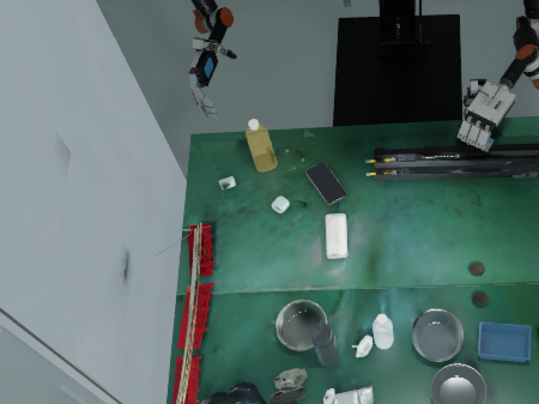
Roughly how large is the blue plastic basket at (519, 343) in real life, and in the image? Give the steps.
Physical span ≈ 14.9 cm
Opposite edges: (477, 339), (530, 344)
Span in the image = √((530 − 477)² + (344 − 339)²) = 53 px
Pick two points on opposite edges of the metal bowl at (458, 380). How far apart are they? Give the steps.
Physical span ≈ 15.6 cm
Opposite edges: (430, 390), (485, 390)
Span in the image = 485 − 430 = 55 px
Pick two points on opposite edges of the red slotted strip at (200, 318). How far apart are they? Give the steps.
Physical span ≈ 20.7 cm
Opposite edges: (196, 348), (207, 283)
Span in the image = √((207 − 196)² + (348 − 283)²) = 66 px
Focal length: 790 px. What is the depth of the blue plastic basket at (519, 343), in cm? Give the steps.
Depth = focal length × physical span / span in the image = 790 × 14.9 / 53 = 222.1 cm
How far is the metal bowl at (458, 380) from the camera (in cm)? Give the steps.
Depth = focal length × physical span / span in the image = 790 × 15.6 / 55 = 224.1 cm
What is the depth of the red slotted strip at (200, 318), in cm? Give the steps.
Depth = focal length × physical span / span in the image = 790 × 20.7 / 66 = 247.8 cm
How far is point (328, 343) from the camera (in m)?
2.17
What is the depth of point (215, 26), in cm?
274.9
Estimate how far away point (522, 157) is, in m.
2.52
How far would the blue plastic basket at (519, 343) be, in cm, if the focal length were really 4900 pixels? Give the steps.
Depth = focal length × physical span / span in the image = 4900 × 14.9 / 53 = 1377.5 cm
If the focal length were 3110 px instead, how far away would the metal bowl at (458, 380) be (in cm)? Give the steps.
Depth = focal length × physical span / span in the image = 3110 × 15.6 / 55 = 882.1 cm
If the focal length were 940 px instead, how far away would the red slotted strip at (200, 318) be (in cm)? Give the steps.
Depth = focal length × physical span / span in the image = 940 × 20.7 / 66 = 294.8 cm
